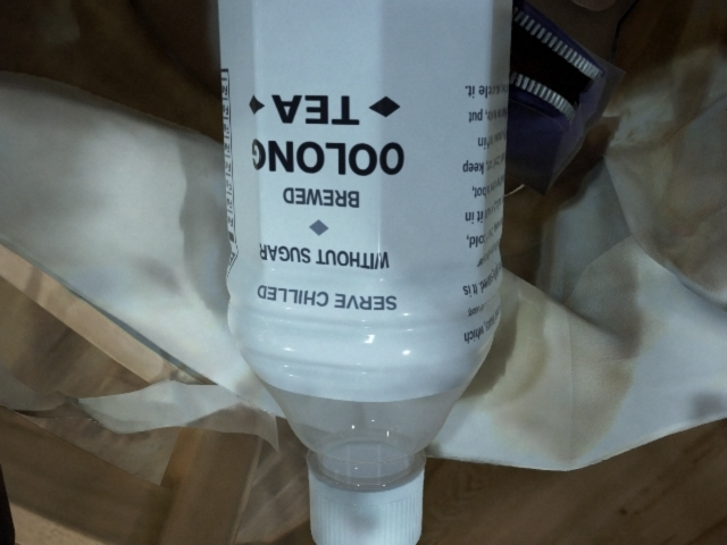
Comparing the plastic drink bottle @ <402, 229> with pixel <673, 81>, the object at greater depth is pixel <673, 81>.
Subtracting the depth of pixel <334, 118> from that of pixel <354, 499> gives 3.9 centimetres.
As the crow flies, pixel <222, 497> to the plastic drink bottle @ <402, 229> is 29.5 centimetres.
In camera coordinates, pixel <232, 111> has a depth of 17.7 centimetres.
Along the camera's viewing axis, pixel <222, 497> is 41.4 centimetres out.
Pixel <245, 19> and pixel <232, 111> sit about 2.3 centimetres from each other.
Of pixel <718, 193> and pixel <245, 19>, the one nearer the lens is pixel <245, 19>.
